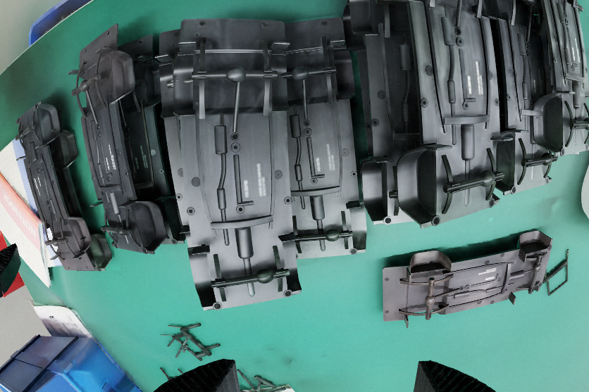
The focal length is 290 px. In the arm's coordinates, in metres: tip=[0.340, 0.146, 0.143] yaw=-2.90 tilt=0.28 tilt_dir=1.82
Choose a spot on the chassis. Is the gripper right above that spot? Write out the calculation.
Chassis: at (452, 29)
Spot straight below the gripper: (328, 243)
Offset right in the picture ≈ 0.075 m
Offset up in the picture ≈ 0.175 m
Picture right, in the arm's axes = (cos(yaw), sin(yaw)) = (cos(-2.90), sin(-2.90)) = (-0.971, -0.239)
Picture up, in the arm's axes = (-sin(yaw), cos(yaw)) = (0.239, -0.971)
Move = offset right * picture right + offset up * picture up = 0.075 * (-0.971, -0.239) + 0.175 * (0.239, -0.971) = (-0.031, -0.188) m
Goal = tip + move = (0.340, 0.146) + (-0.031, -0.188) = (0.309, -0.042) m
Length of the move = sqrt((-0.031)^2 + (-0.188)^2) = 0.191 m
Lined up (within 0.02 m)? 0.191 >= 0.02, so no
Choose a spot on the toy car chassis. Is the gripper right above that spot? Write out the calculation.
Toy car chassis: at (116, 182)
Spot straight below the gripper: (328, 243)
Offset right in the picture ≈ -0.176 m
Offset up in the picture ≈ 0.074 m
Picture right, in the arm's axes = (cos(yaw), sin(yaw)) = (cos(-2.90), sin(-2.90)) = (-0.971, -0.239)
Picture up, in the arm's axes = (-sin(yaw), cos(yaw)) = (0.239, -0.971)
Move = offset right * picture right + offset up * picture up = -0.176 * (-0.971, -0.239) + 0.074 * (0.239, -0.971) = (0.189, -0.030) m
Goal = tip + move = (0.340, 0.146) + (0.189, -0.030) = (0.529, 0.116) m
Length of the move = sqrt(0.189^2 + (-0.030)^2) = 0.191 m
Lined up (within 0.02 m)? 0.191 >= 0.02, so no
